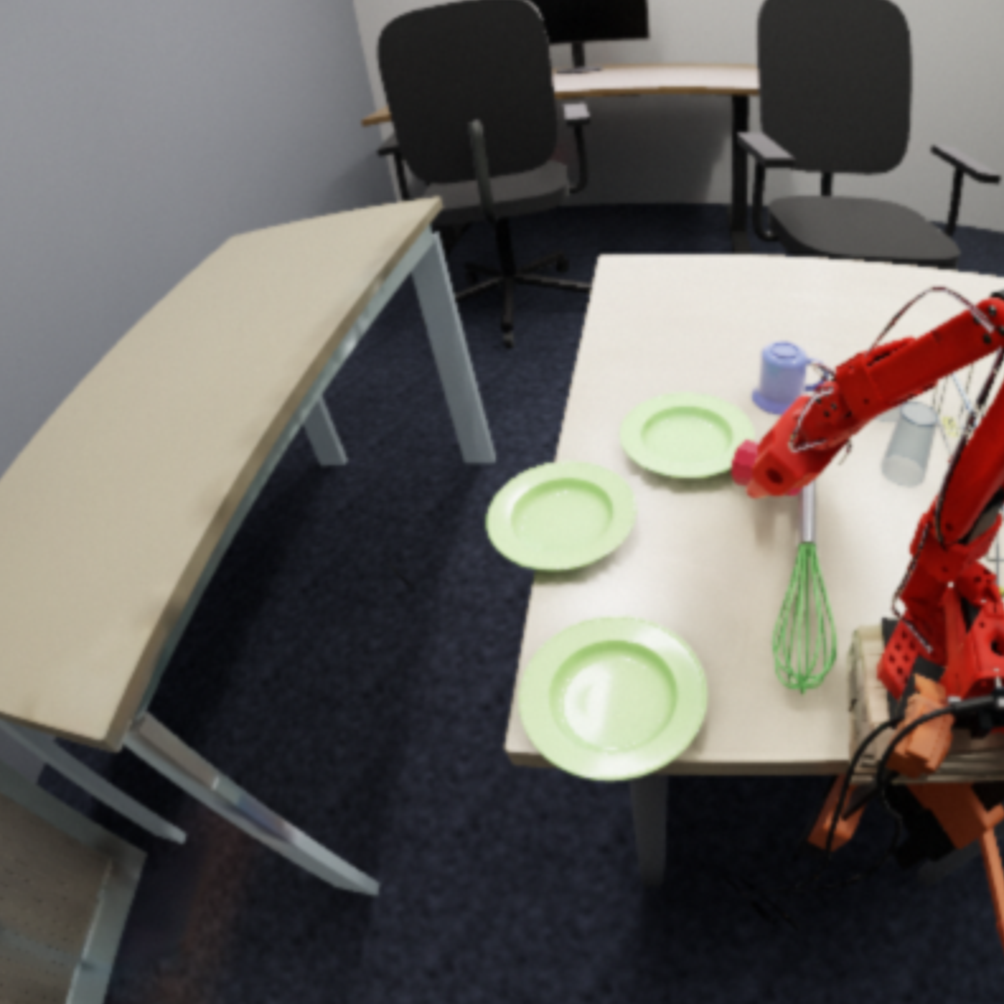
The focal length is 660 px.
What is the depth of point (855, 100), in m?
1.438
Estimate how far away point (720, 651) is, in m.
0.469
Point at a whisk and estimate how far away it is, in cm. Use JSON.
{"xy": [809, 527], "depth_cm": 50.9}
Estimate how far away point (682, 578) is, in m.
0.516
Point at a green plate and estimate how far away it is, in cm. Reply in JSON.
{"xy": [552, 509], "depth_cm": 57.5}
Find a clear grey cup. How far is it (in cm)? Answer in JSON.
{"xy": [906, 448], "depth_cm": 53.5}
